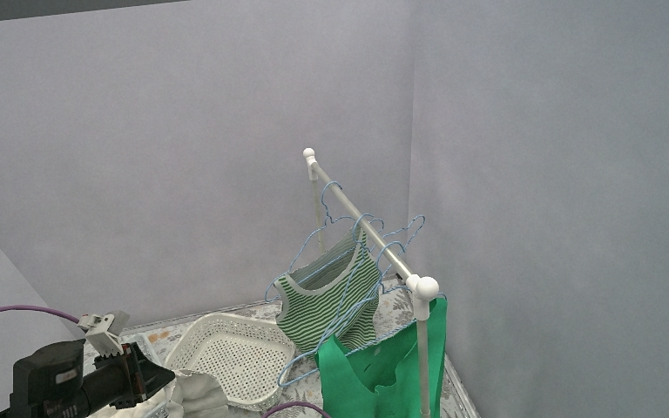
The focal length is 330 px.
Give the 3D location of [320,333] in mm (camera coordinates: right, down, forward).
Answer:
(-36, 313, 832)

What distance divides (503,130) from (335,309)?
566mm

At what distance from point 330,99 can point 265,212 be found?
0.395 m

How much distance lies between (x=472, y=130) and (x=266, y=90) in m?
0.505

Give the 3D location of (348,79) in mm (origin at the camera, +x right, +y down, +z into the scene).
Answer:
(35, -338, 862)

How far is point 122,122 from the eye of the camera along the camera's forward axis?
0.818 m

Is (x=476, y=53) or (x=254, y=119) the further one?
(x=254, y=119)

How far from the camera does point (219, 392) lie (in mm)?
711

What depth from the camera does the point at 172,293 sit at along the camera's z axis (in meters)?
1.126

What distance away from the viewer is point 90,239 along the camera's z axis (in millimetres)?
967

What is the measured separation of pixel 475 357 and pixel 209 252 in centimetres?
82.8

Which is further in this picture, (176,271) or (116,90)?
(176,271)

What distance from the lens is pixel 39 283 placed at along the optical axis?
1.014 m

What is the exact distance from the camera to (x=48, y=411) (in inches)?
17.48

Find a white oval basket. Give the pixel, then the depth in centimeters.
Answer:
(246,404), 81.0 centimeters

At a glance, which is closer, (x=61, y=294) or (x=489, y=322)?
(x=489, y=322)

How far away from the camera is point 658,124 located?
331 millimetres

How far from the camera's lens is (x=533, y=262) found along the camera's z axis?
0.551 metres
